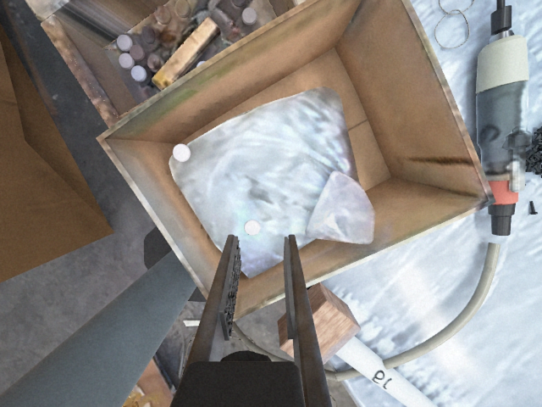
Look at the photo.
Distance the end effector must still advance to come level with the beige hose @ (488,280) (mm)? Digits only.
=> 90
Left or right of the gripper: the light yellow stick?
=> left
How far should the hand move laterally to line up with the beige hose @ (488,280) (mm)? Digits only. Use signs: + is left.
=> -296
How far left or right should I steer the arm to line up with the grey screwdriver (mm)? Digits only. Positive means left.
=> -266
